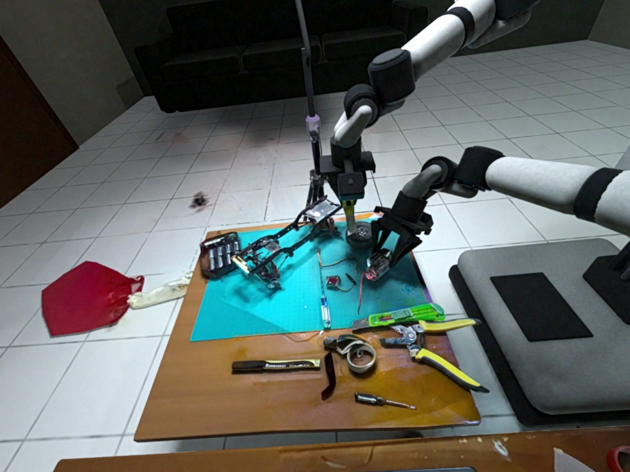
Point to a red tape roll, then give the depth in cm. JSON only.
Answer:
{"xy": [617, 467], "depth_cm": 34.2}

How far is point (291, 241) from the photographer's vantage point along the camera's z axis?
27.74 inches

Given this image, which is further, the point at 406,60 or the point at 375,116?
the point at 375,116

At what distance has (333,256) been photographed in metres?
0.650

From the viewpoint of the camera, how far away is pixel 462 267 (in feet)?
3.007

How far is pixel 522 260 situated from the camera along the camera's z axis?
0.867m

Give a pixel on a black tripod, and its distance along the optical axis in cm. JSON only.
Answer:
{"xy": [314, 175], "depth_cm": 84.1}

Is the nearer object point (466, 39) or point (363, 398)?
point (363, 398)

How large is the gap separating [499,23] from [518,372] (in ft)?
2.407

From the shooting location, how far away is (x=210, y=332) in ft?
1.777

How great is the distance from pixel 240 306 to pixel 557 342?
74.3 centimetres

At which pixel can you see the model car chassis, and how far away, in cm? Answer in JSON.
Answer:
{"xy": [319, 217], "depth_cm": 66.6}

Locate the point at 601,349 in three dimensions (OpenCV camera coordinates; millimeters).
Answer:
(658, 262, 657)

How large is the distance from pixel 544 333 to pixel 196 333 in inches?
31.29

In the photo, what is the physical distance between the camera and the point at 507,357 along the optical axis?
717mm

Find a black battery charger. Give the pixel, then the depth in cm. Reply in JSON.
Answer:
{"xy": [221, 252], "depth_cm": 66.4}

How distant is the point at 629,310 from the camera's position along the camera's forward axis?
679 mm

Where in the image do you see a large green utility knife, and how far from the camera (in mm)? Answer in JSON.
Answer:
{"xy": [419, 312], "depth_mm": 519}

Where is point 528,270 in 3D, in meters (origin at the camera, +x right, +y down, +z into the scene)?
(0.627, 0.100, 0.839)

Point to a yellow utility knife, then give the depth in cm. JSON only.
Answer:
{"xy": [350, 207], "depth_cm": 59.2}

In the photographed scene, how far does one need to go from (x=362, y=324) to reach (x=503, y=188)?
0.311 metres

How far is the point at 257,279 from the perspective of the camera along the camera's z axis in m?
0.626

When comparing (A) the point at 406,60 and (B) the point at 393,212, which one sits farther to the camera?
(B) the point at 393,212
